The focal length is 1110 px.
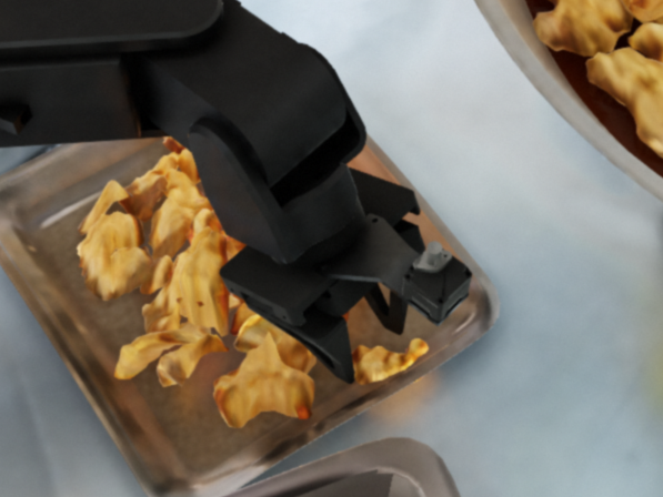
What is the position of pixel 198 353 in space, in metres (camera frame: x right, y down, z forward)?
(-0.080, 0.063, 0.670)

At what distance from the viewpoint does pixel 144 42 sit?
1.781ft

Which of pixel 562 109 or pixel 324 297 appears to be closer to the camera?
pixel 562 109

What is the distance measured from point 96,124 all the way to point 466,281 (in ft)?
0.681

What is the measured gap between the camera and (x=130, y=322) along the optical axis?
2.329 ft

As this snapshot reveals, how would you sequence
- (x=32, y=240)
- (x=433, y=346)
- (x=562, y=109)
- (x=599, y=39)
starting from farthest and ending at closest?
(x=32, y=240) → (x=433, y=346) → (x=599, y=39) → (x=562, y=109)

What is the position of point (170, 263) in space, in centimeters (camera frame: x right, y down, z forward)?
(-10.3, 1.0, 71.9)

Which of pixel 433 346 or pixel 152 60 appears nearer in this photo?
pixel 152 60

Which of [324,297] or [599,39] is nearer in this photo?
[599,39]

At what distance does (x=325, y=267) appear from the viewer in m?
0.587

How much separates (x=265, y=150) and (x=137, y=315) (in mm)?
221

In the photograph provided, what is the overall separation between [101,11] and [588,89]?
0.239 metres

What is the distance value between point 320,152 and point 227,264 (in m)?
0.087

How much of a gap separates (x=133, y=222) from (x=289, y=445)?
0.200 m

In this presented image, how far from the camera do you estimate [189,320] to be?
0.684 meters

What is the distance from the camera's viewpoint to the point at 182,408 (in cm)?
67.4

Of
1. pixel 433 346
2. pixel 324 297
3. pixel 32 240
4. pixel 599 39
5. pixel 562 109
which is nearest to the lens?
pixel 562 109

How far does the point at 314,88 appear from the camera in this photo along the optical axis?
0.546 meters

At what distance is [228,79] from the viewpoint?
21.26 inches

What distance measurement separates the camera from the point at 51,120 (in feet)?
1.886

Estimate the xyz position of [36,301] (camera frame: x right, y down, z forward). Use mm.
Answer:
(-184, 33, 698)

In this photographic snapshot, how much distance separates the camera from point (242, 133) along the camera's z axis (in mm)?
527

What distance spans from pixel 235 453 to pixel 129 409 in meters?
0.068
